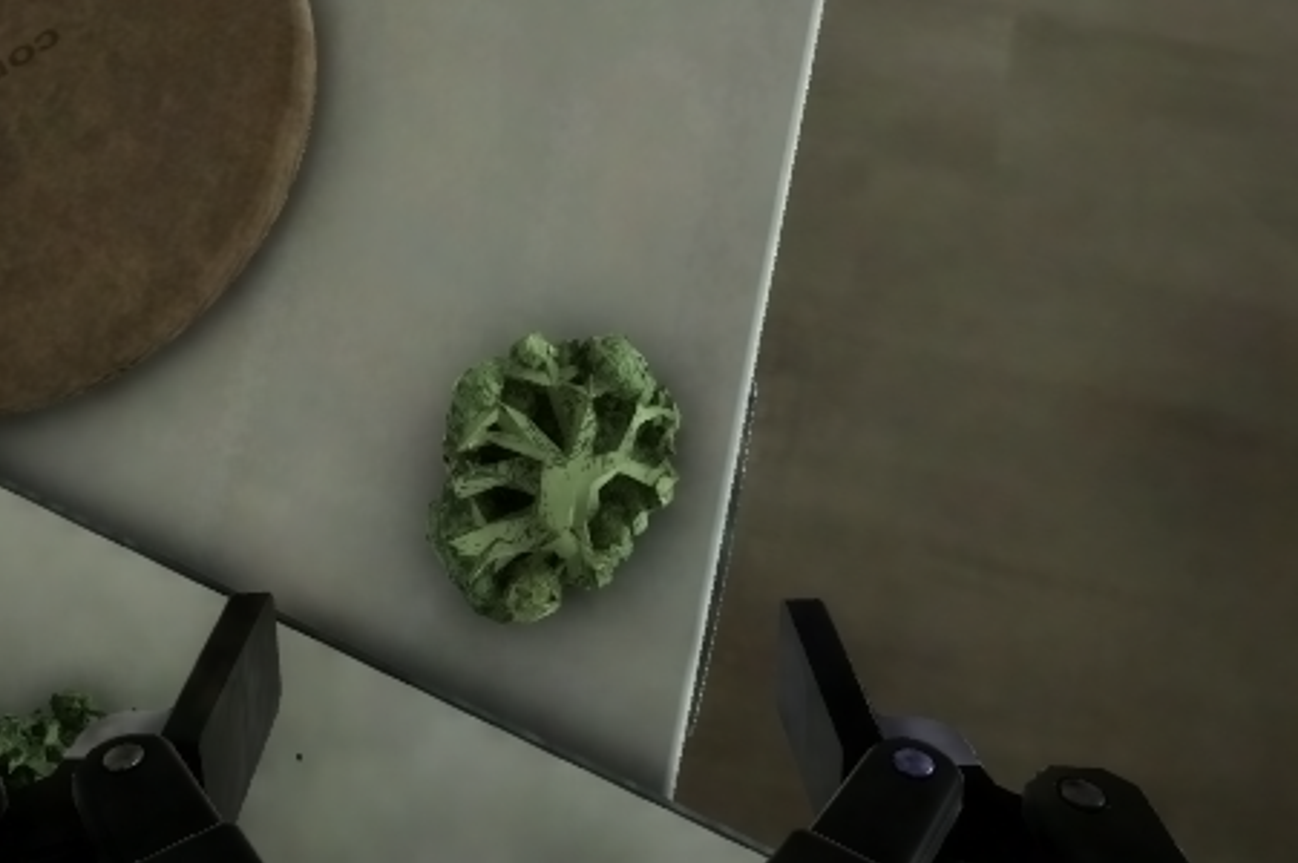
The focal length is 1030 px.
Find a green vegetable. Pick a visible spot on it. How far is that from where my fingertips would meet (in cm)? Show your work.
Where the fingertips would meet: at (530, 608), depth: about 18.4 cm
Green vegetable: at (525, 444), depth: about 22.3 cm
Ahead = object depth - fingertip depth = 22.3 - 18.4 = 3.9 cm
Right of the fingertips: about -0.2 cm
Down from the fingertips: about -2.5 cm
Straight-line distance = sqrt(ahead^2 + right^2 + down^2) = sqrt(3.9^2 + (-0.2)^2 + (-2.5)^2) = 4.6 cm
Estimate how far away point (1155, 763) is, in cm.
106.8
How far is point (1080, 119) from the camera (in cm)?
124.8
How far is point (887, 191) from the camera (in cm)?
124.6
